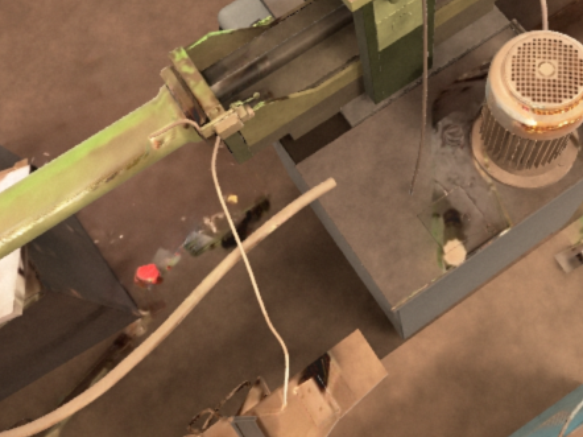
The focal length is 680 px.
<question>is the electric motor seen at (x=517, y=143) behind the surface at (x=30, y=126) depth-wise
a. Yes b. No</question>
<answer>b. No</answer>
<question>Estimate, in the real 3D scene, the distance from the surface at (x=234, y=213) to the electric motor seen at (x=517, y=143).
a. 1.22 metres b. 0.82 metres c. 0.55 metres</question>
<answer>a. 1.22 metres</answer>
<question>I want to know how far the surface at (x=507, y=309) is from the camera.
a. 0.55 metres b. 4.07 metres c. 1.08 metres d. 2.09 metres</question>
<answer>d. 2.09 metres</answer>
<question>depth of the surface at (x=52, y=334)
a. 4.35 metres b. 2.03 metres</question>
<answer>b. 2.03 metres</answer>
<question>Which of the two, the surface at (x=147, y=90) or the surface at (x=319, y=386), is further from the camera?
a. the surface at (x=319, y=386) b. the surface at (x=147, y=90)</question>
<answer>b. the surface at (x=147, y=90)</answer>
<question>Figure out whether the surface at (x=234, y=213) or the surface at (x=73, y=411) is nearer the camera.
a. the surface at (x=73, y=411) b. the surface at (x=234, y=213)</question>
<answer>a. the surface at (x=73, y=411)</answer>
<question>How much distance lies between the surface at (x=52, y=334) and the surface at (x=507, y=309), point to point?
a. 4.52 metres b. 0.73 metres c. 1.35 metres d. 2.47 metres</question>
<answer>c. 1.35 metres</answer>
